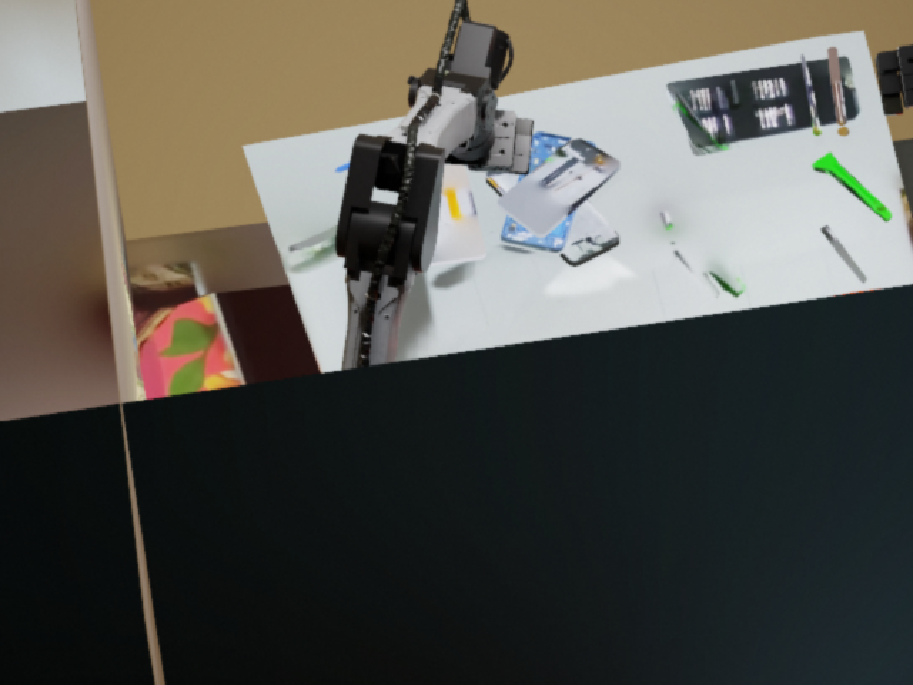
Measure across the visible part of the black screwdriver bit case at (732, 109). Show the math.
Physical size ≈ 15.7 cm
Opposite edges: (677, 120), (807, 95)
Size in the image = sqrt((807 - 677)^2 + (120 - 95)^2) = 132 px
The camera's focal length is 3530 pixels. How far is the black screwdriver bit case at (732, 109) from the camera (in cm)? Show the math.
Distance = focal length * physical size / size in the image = 3530 * 15.7 / 132 = 419.9 cm
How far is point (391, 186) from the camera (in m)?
3.58
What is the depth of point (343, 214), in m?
3.55
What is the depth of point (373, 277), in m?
3.54
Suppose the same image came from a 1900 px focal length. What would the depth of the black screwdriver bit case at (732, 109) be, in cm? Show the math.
Distance = focal length * physical size / size in the image = 1900 * 15.7 / 132 = 226.0 cm
